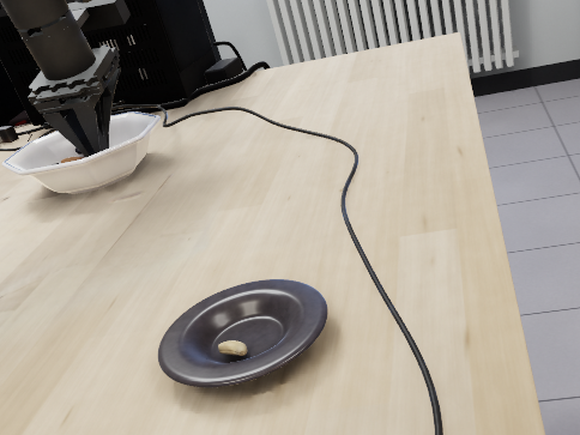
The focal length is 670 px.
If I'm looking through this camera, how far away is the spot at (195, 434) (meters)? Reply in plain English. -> Depth: 0.367 meters.
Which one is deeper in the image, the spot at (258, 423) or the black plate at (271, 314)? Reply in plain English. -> The black plate at (271, 314) is the farther one.
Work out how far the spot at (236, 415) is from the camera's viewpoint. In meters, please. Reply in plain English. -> Roughly 0.372 meters.
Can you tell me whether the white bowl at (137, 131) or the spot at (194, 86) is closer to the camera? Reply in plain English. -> I'd say the white bowl at (137, 131).
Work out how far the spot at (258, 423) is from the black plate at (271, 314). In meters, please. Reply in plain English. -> The distance is about 0.096 meters.
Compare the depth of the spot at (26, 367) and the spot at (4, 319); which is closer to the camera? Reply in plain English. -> That would be the spot at (26, 367).
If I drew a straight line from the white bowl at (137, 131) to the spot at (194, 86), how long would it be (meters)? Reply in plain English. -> Around 0.258 meters.
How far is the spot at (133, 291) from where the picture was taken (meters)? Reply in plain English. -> The camera is 0.546 meters from the spot at (133, 291).
